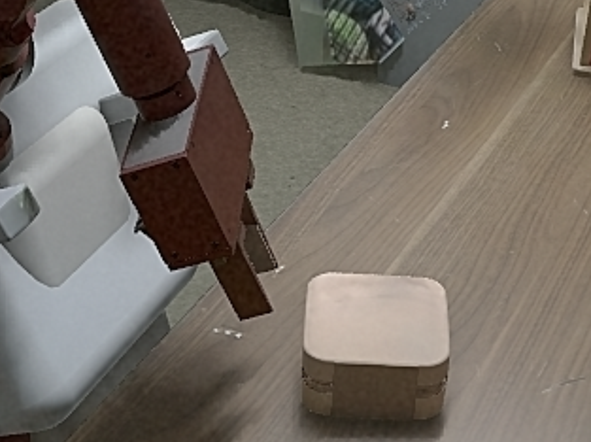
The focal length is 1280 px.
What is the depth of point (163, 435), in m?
0.840
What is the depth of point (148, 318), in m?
1.316
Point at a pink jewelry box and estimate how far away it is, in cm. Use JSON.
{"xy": [376, 335], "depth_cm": 85.5}
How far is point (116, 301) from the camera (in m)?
1.272
